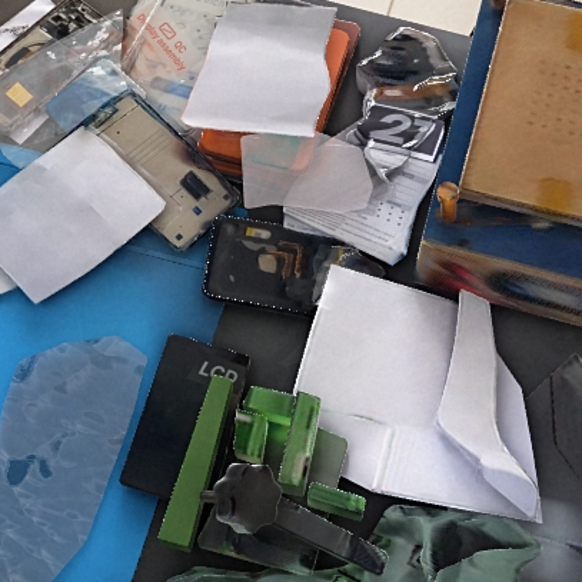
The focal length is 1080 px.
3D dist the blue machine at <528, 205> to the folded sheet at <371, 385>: 18 cm
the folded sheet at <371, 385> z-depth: 83 cm
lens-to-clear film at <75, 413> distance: 83 cm
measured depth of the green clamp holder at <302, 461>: 76 cm
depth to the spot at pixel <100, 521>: 80 cm
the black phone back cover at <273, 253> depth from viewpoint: 87 cm
